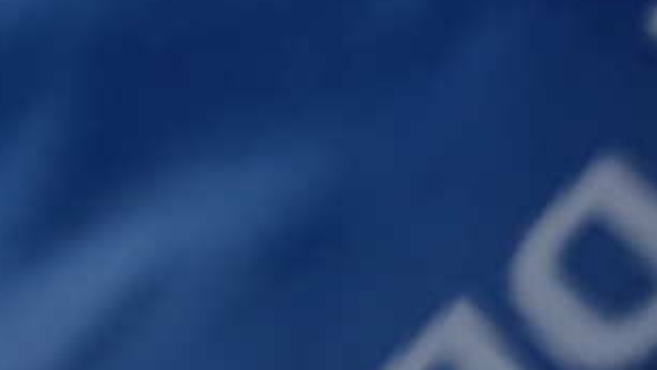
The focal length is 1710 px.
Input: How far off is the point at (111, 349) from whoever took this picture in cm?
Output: 22.2 cm
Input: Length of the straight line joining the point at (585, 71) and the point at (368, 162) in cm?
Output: 3.1 cm
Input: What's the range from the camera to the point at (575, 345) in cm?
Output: 17.8 cm
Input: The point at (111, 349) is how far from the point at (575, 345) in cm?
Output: 7.0 cm
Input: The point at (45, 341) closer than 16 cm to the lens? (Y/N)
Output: N
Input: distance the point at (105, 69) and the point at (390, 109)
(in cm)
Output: 6.5 cm
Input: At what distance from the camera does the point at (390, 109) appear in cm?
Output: 22.6 cm
